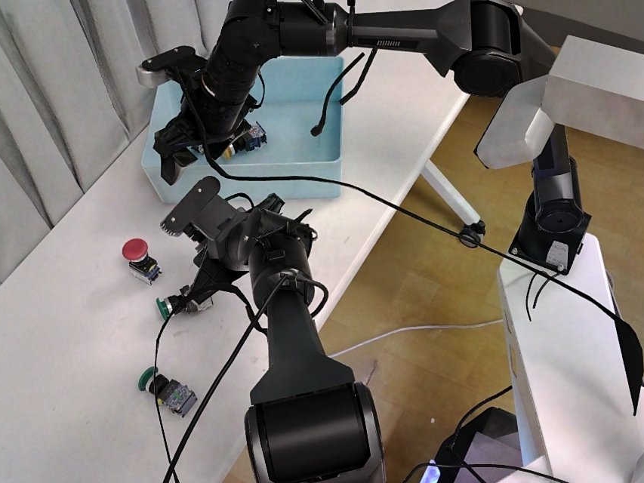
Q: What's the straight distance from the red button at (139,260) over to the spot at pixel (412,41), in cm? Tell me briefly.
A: Roughly 55.1 centimetres.
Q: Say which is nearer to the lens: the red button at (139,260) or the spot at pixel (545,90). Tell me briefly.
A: That's the spot at pixel (545,90).
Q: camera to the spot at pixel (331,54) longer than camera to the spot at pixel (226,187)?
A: No
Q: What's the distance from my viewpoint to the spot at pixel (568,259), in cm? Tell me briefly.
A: Around 104.2 centimetres.
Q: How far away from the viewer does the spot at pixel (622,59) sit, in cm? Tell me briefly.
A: 45.7 centimetres, roughly.
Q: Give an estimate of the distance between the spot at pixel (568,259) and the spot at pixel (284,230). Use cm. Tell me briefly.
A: 50.6 centimetres or so.
